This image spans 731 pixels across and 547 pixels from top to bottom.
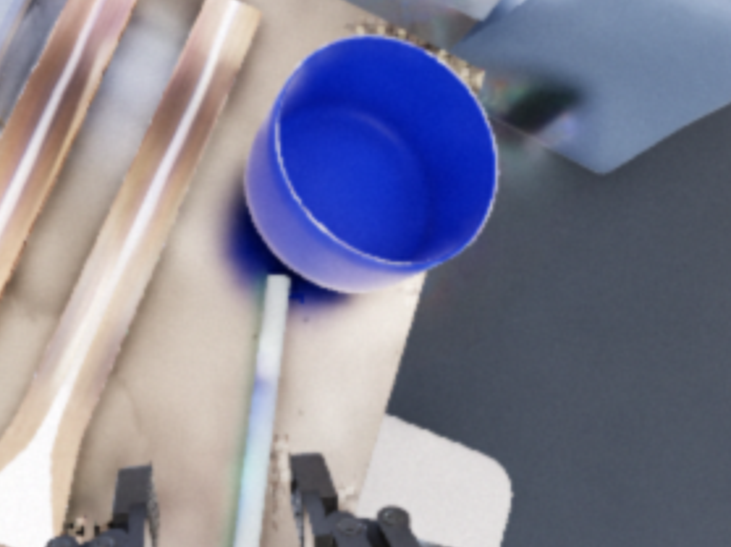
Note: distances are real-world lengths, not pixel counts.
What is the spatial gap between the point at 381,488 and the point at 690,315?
0.96 m

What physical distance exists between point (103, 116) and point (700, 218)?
5.429ft

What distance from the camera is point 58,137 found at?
326mm

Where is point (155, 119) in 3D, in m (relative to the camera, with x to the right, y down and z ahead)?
(-0.115, -0.082, 0.351)

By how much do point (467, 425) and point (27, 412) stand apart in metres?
1.18

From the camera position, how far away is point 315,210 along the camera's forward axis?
38.8cm

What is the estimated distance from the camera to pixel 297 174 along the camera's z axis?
15.32 inches

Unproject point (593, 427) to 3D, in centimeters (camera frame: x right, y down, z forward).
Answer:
(43.6, 32.3, 151.1)

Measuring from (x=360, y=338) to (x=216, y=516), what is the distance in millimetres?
126

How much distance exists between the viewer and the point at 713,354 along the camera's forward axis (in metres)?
1.69

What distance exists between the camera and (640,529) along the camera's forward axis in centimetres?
149.8

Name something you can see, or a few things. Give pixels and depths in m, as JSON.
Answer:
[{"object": "blue round container", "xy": [352, 124], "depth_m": 0.411}]

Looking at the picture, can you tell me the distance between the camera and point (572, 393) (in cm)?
151.0

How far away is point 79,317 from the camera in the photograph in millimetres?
309

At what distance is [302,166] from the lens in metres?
0.39
